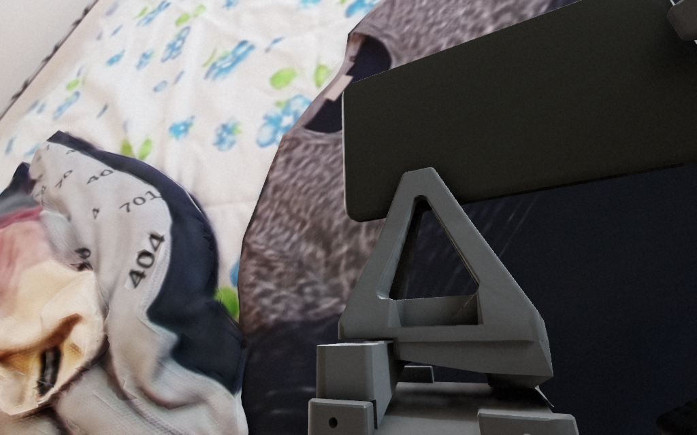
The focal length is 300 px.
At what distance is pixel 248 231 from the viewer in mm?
367

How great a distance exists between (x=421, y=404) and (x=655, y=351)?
0.187m

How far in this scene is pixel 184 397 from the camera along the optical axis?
0.287 meters

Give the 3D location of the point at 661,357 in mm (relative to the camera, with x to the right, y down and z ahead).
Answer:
(196, 88, 190)

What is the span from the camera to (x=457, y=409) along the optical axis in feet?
0.337

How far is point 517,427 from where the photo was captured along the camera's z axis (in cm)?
6.4

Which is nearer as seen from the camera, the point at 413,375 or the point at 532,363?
the point at 532,363

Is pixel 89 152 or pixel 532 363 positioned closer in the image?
pixel 532 363

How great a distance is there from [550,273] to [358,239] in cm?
16.1

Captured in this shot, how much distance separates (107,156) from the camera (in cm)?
56.2

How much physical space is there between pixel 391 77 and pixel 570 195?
17.7 cm

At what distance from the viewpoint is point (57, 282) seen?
364mm

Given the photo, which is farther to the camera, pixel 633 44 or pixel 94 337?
pixel 94 337

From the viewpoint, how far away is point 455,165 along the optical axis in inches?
5.40

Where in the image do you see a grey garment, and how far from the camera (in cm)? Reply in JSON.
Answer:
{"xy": [147, 271], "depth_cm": 32.5}

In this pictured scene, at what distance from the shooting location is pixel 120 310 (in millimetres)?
311

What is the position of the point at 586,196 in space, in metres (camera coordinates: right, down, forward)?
(0.184, -0.016, 0.235)

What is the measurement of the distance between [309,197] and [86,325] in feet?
0.839
